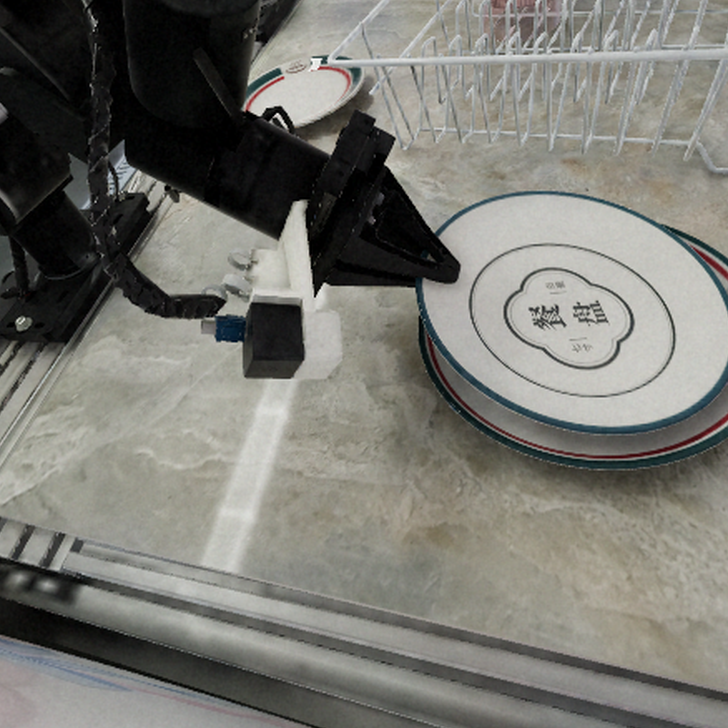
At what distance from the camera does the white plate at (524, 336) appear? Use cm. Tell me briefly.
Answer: Roughly 29.0 cm.
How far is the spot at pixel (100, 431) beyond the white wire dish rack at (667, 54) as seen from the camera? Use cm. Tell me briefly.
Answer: Something like 8.4 cm.
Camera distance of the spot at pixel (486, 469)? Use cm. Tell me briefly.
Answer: Around 29.2 cm.
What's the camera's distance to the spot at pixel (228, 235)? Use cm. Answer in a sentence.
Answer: It's 48.0 cm away.
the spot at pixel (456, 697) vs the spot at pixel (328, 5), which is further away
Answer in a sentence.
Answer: The spot at pixel (328, 5) is more distant.
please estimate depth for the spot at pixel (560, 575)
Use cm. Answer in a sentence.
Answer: It's about 25.4 cm away.
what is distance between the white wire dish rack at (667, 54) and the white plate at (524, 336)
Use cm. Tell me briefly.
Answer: Just about 18.8 cm.
